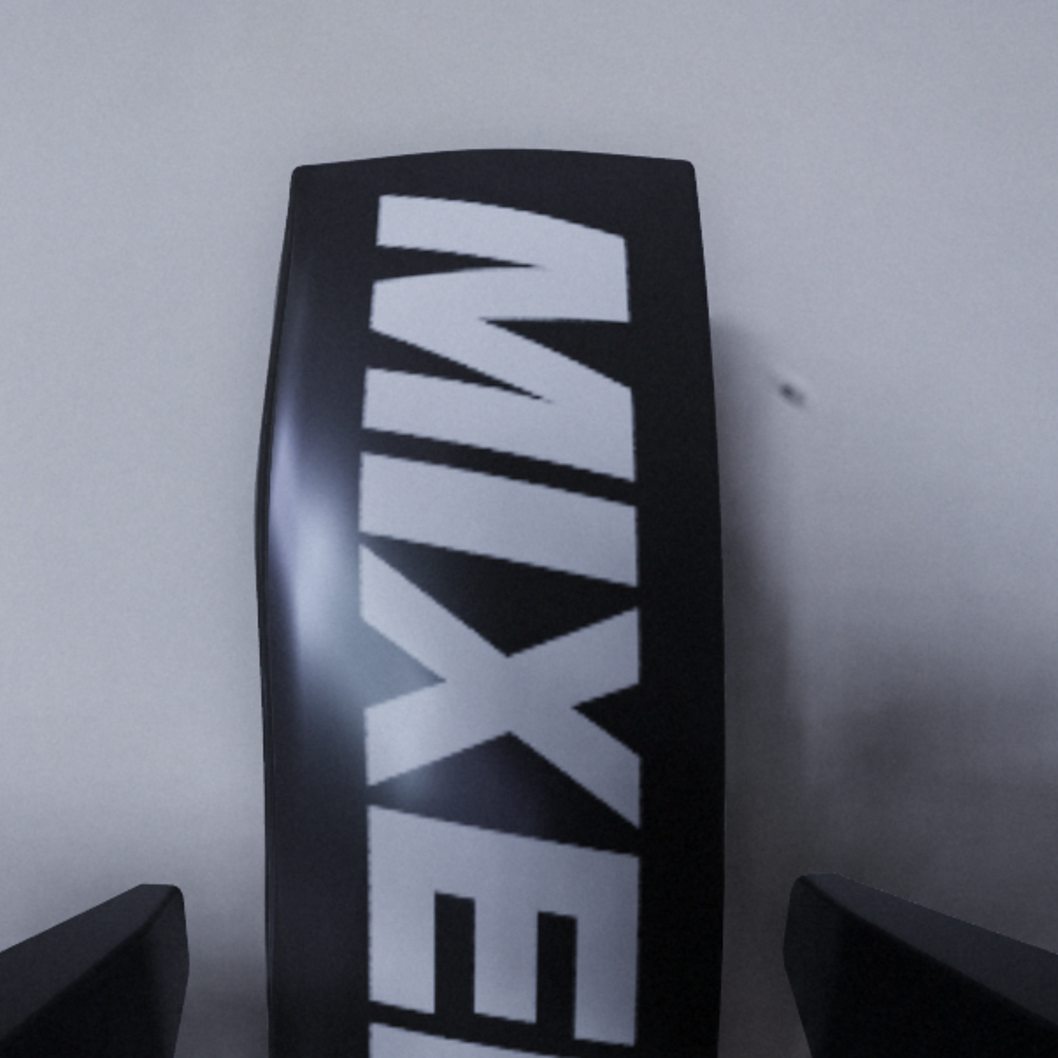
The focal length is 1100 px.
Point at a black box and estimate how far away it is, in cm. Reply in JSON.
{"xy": [406, 507], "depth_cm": 9.5}
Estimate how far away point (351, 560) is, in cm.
9.5
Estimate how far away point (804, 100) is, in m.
0.143
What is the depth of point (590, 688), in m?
0.093
